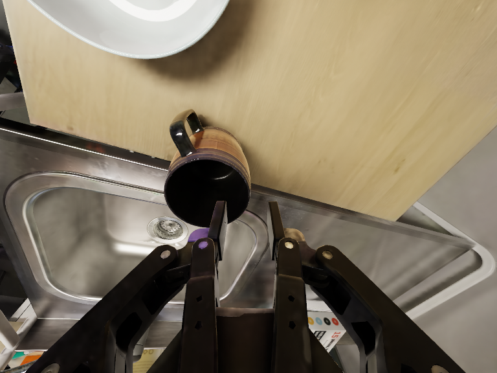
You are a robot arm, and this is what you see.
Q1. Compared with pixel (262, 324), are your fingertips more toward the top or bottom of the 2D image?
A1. top

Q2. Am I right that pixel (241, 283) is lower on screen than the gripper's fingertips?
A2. yes

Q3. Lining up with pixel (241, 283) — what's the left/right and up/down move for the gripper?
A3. left: 19 mm, down: 384 mm

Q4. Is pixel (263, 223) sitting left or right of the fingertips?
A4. right

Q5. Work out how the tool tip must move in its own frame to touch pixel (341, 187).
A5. right: 174 mm, down: 85 mm, forward: 172 mm

